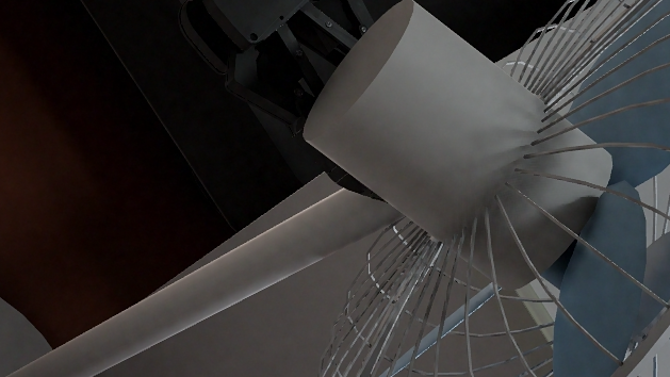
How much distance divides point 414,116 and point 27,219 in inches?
45.80

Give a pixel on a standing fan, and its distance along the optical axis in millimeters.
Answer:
[624, 123], 1408 millimeters

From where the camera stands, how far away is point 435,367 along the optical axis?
4.150 ft

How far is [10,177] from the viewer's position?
2.426 metres

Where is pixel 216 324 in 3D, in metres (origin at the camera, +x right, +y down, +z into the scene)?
(-0.100, 0.115, 2.117)

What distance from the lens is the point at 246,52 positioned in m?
1.390

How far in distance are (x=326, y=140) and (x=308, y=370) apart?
2.385ft

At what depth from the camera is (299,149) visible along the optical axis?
227.4cm

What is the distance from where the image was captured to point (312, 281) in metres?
1.960

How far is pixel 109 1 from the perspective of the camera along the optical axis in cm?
234.9

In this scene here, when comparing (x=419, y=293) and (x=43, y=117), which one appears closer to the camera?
(x=419, y=293)

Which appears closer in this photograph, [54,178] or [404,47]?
[404,47]

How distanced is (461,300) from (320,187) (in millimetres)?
152

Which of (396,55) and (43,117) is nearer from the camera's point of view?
(396,55)

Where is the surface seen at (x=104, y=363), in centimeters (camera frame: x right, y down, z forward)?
(-16.9, 12.9, 183.2)

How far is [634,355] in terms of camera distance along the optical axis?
118.6 centimetres

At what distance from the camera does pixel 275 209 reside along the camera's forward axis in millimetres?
1951

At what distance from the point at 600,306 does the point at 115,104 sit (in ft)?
4.226
